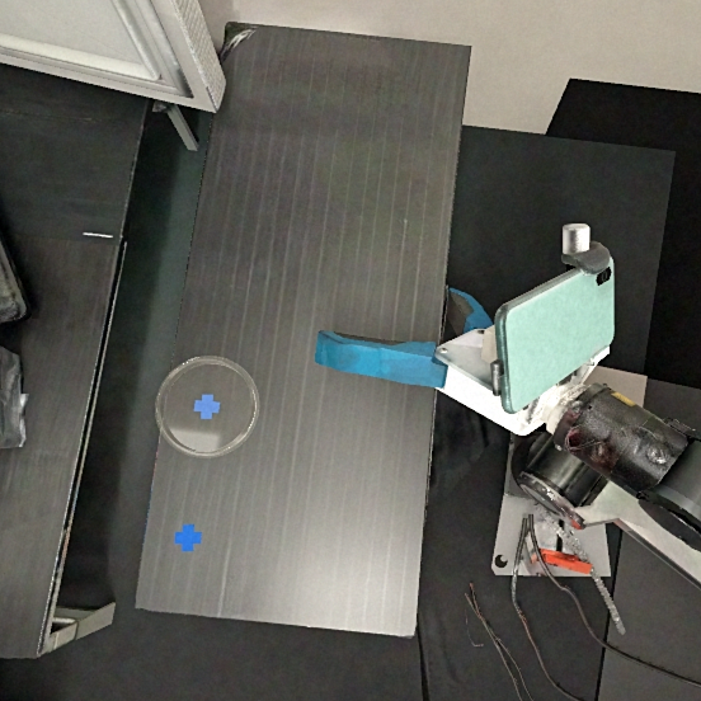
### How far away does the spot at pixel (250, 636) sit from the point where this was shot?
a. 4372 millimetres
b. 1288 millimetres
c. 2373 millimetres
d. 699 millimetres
d

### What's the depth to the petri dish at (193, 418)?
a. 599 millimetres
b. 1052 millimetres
a

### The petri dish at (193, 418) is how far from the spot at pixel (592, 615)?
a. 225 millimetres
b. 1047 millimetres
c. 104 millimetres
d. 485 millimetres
d

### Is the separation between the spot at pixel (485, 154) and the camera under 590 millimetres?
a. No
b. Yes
a

